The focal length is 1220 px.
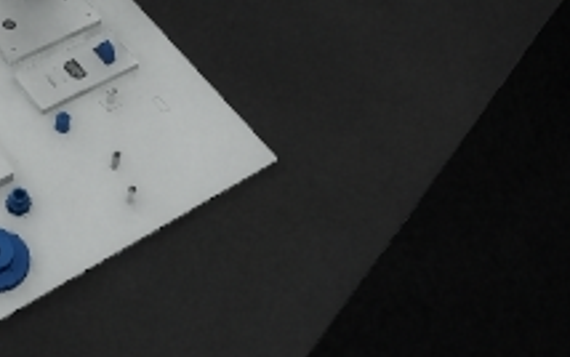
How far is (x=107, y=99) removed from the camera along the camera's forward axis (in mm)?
1170

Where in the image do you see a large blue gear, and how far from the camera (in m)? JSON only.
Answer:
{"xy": [3, 270], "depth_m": 1.031}

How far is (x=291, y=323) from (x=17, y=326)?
9.60 inches

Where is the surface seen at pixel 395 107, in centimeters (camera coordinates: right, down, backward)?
(11.3, -7.3, -127.6)

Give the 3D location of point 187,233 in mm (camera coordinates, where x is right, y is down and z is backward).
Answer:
(-90, 50, -1125)

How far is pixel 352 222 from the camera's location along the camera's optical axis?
118.0cm

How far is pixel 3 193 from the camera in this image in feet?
3.58

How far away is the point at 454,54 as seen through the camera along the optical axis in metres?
1.34

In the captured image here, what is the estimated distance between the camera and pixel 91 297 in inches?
41.82

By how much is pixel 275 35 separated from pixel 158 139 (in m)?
0.20

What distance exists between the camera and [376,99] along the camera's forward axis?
127.6cm

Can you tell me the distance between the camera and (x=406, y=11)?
136.1 centimetres

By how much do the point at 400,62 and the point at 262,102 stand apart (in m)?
0.17

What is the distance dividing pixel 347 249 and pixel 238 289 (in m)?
0.12

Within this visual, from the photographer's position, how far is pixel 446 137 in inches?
50.02
